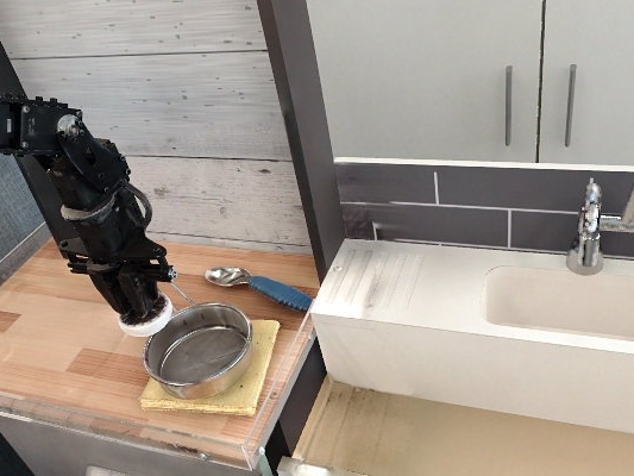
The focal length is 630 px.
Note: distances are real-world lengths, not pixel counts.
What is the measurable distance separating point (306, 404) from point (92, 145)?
30.9cm

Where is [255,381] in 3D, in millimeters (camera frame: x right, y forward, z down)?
(-53, 538, 123)

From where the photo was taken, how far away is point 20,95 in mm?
394

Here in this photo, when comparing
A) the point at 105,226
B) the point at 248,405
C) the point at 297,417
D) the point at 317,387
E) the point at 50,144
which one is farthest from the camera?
the point at 317,387

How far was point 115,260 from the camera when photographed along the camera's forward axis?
18.77 inches

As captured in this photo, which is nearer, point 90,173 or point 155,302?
point 90,173

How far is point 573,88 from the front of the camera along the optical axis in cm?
99.9

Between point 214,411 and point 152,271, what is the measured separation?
132mm

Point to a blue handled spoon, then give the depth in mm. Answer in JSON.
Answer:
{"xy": [270, 288], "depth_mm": 616}

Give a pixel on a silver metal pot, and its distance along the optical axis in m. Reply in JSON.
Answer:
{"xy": [201, 333], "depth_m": 0.595}

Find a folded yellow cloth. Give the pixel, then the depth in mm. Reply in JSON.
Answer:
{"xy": [159, 400], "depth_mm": 534}

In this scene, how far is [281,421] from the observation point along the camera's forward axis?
54.2 centimetres

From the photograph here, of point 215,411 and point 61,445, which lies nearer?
point 215,411

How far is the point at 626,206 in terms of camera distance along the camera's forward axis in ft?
1.649

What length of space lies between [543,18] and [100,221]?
81.1 centimetres

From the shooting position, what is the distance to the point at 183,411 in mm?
532

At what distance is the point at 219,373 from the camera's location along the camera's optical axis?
51.2 centimetres

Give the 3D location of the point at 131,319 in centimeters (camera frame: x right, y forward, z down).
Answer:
(-15.4, 52.3, 6.8)

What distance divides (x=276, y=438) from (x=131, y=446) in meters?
0.142

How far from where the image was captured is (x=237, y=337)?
0.583 metres
